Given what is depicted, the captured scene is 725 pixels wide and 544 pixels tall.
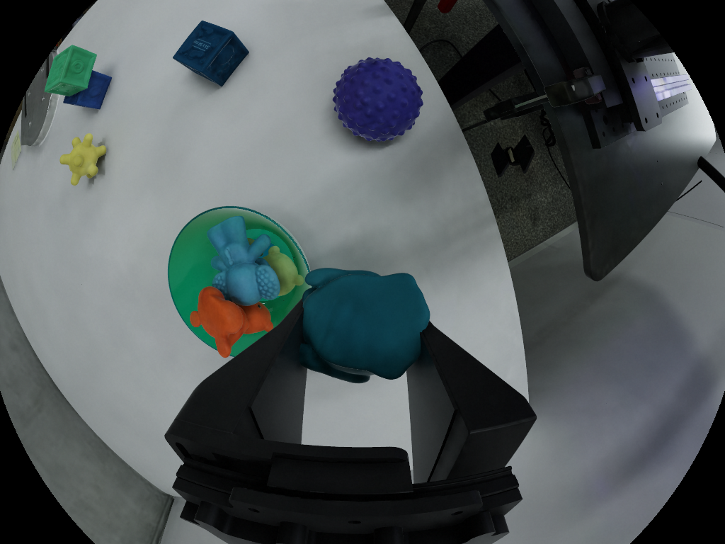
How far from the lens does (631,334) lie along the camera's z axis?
1.334 feet

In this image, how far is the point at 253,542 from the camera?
33mm

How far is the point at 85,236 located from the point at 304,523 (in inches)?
19.98

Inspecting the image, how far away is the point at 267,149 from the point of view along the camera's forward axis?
0.838ft

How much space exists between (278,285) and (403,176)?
176mm

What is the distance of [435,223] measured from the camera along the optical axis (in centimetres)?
29.5

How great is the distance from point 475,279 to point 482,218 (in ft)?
0.261

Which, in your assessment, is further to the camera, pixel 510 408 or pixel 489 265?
pixel 489 265

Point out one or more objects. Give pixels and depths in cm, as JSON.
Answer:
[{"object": "purple ball", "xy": [393, 91], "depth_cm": 17.5}, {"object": "dark blue cube", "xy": [205, 54], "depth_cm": 16.8}]

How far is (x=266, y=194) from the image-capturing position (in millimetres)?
271

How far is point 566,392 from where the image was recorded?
425 millimetres

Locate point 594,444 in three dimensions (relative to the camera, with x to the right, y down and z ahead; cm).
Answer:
(44.6, 33.1, 28.3)

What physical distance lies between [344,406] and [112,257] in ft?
1.434

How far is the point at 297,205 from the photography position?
0.278 meters

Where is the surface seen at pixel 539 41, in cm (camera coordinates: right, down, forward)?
(16.7, -21.7, 13.7)

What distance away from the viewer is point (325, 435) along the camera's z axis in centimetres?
39.8

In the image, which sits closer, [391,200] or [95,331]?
[391,200]

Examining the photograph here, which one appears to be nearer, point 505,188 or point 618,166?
point 618,166
